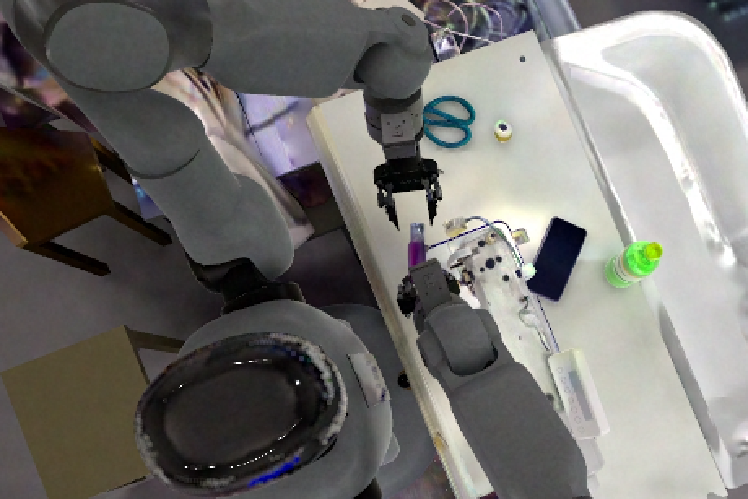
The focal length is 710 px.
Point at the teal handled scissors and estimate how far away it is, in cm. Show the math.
Pixel: (465, 129)
Edges: (448, 96), (448, 147)
Apparent span = 147 - 96 = 51 px
True span: about 10.9 cm
Distance = focal length * true span / apparent span = 710 * 10.9 / 51 = 151.7 cm
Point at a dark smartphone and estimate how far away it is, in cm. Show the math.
Pixel: (552, 286)
Edges: (539, 297), (570, 222)
Apparent span = sqrt((570 - 539)^2 + (297 - 222)^2) = 81 px
True span: about 16.8 cm
Distance = focal length * true span / apparent span = 710 * 16.8 / 81 = 147.3 cm
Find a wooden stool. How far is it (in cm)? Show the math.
Pixel: (109, 377)
Edges: (85, 340), (139, 481)
Apparent span = sqrt((139 - 85)^2 + (481 - 340)^2) = 151 px
True span: about 35.7 cm
Distance = focal length * true span / apparent span = 710 * 35.7 / 151 = 167.9 cm
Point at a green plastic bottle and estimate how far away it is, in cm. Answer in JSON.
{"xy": [621, 270], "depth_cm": 133.9}
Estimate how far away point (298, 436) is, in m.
0.56
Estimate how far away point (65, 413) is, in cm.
165.2
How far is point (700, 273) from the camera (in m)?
1.71
